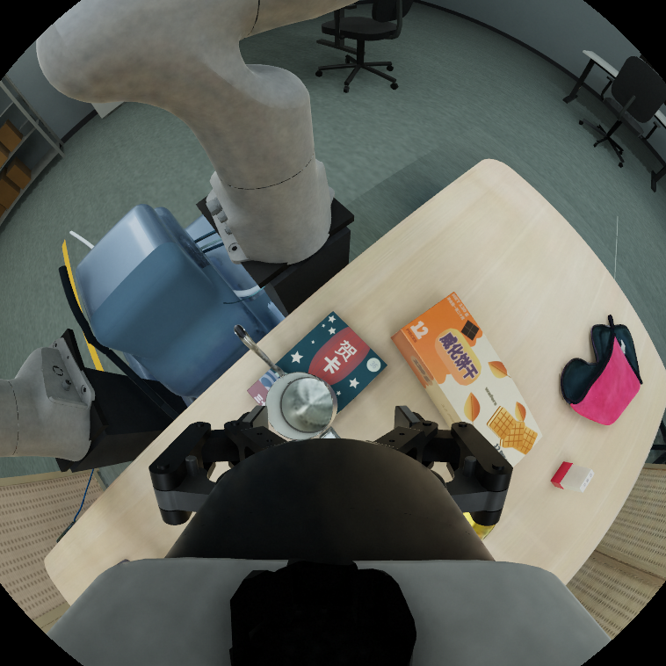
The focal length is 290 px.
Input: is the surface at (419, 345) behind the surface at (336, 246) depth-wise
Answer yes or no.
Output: No.
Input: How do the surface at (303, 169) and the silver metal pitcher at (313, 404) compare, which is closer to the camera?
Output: The surface at (303, 169).
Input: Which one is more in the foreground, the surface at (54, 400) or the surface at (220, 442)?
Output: The surface at (220, 442).
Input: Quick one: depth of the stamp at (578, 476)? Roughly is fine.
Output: 26cm.
